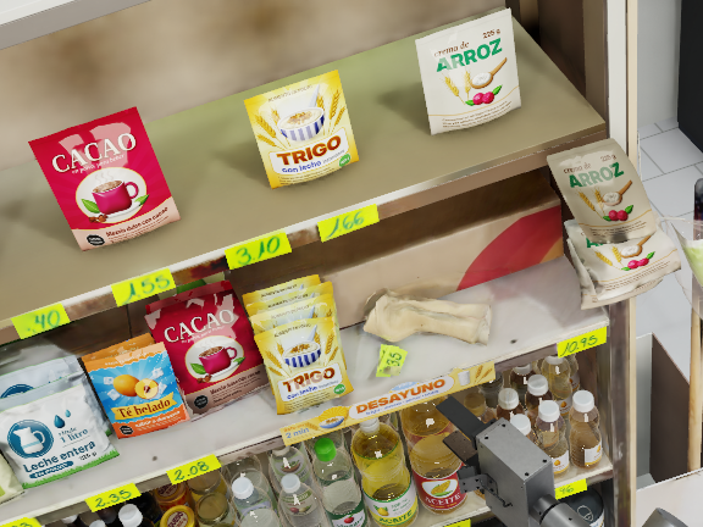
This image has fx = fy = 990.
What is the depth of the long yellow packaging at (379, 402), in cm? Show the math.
Physical span ≈ 29.9 cm
Edge pixels: (281, 434), (494, 366)
Span in the image = √((494 - 281)² + (434 - 366)²) = 224 px
Depth = focal length · physical span / span in the image = 990 · 29.9 / 224 = 132.1 cm
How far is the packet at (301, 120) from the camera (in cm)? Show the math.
Physical span ≈ 11.4 cm
Edge pixels: (290, 84), (319, 176)
Span in the image = √((319 - 290)² + (176 - 84)²) = 96 px
Depth = focal length · physical span / span in the image = 990 · 11.4 / 96 = 117.6 cm
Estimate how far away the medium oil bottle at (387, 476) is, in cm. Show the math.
Physical span ≈ 7.5 cm
Edge pixels: (361, 484), (408, 470)
Span in the image = √((408 - 361)² + (484 - 470)²) = 49 px
Depth = focal length · physical span / span in the image = 990 · 7.5 / 49 = 151.5 cm
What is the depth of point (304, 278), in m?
1.343
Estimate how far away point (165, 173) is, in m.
1.240
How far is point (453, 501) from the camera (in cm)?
153.1
